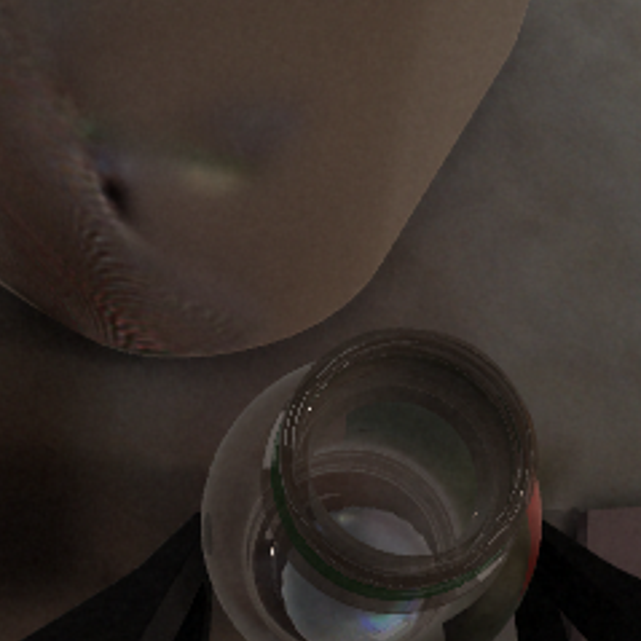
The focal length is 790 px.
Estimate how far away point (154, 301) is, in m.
0.24
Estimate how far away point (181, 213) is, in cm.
18.3
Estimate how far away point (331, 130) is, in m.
0.18
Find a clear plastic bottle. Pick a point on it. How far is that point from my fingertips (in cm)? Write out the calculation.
Where the fingertips would meet: at (363, 536), depth ≈ 16.0 cm
Clear plastic bottle: at (414, 532), depth ≈ 26.3 cm
Ahead = object depth − fingertip depth = 26.3 − 16.0 = 10.3 cm
Right of the fingertips ≈ 2.5 cm
Down from the fingertips ≈ 1.2 cm
Straight-line distance = √(ahead² + right² + down²) = √(10.3² + 2.5² + 1.2²) = 10.7 cm
